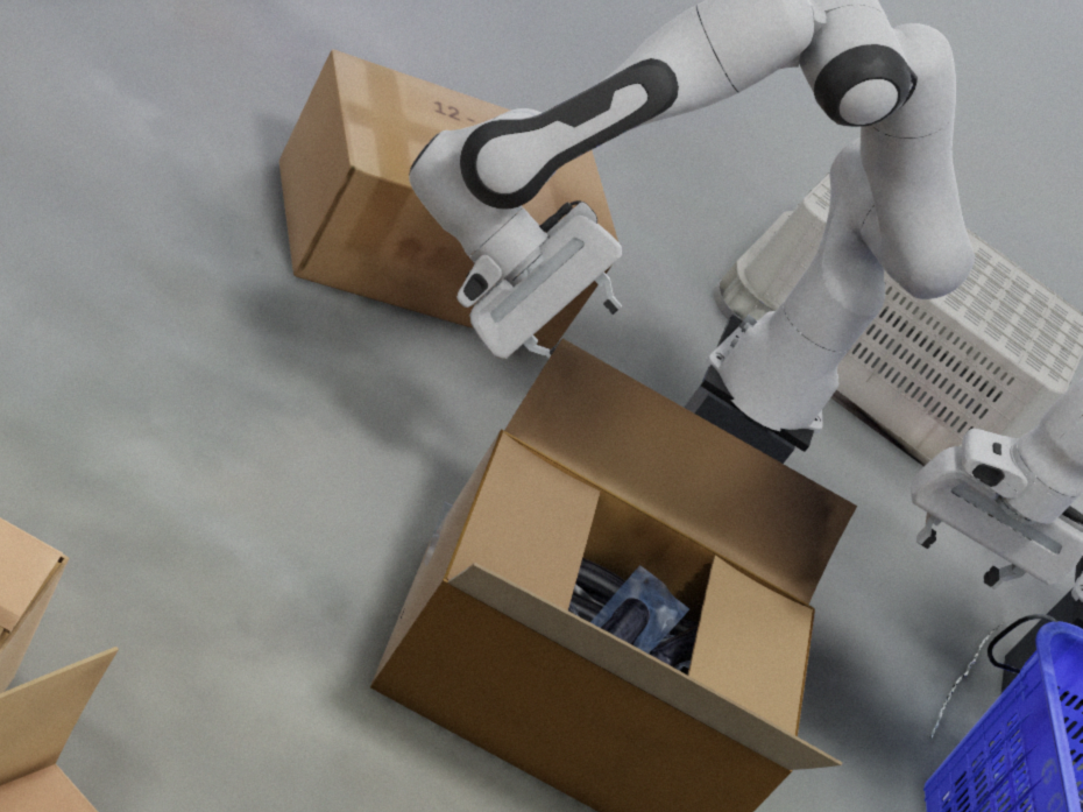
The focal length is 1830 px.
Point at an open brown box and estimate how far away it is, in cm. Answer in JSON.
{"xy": [492, 655], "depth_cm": 201.0}
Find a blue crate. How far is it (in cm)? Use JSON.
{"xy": [1056, 806], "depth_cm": 208.0}
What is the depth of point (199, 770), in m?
1.89
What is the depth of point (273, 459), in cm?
228.0
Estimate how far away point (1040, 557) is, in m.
2.03
